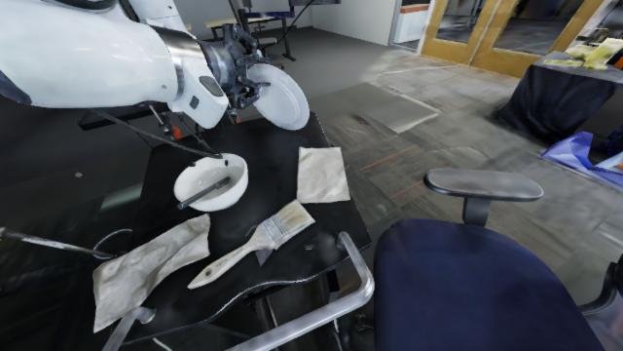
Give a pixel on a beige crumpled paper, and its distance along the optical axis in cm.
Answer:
[323,178], 39.8 cm

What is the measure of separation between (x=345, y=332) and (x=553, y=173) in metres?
1.755

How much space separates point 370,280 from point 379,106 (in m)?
2.249

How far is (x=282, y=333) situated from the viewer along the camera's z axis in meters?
0.157

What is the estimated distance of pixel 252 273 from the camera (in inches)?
10.90

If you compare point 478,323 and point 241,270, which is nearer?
point 241,270

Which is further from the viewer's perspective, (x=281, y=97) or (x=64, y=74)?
(x=281, y=97)

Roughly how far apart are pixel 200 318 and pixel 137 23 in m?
0.369

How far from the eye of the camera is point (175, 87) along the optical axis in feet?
0.767

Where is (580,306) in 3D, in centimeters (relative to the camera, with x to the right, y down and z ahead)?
(64.5, 31.4, 43.6)

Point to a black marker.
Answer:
(202, 193)

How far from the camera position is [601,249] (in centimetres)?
91.2

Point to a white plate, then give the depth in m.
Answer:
(283, 108), 0.477 m

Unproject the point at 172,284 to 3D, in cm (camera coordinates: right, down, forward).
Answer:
(-20.9, 16.3, 27.4)

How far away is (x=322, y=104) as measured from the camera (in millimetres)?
2255

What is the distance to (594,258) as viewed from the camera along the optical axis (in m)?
0.884

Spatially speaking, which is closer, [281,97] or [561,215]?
[281,97]

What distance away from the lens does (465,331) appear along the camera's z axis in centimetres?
39.6

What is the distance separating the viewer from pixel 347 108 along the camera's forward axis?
84.19 inches

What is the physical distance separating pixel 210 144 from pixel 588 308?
1028mm

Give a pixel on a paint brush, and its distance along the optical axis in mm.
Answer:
(261,237), 302 mm
